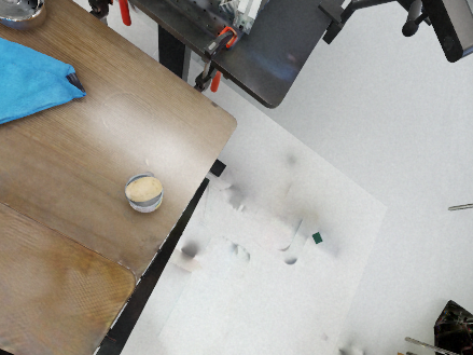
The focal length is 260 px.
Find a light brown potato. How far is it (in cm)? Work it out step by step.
Position in the image: (152, 183)
Edge pixels: (127, 196), (160, 182)
Span in the image = sqrt((160 - 127)^2 + (196 - 182)^2) = 36 px
True span ≈ 6.0 cm
Distance from the camera = focal length * true span / span in the image = 260 * 6.0 / 36 = 43.3 cm
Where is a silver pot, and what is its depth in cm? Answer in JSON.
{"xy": [37, 21], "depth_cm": 49.5}
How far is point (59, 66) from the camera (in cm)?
50.7
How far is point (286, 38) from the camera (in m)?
0.622
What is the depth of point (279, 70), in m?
0.600
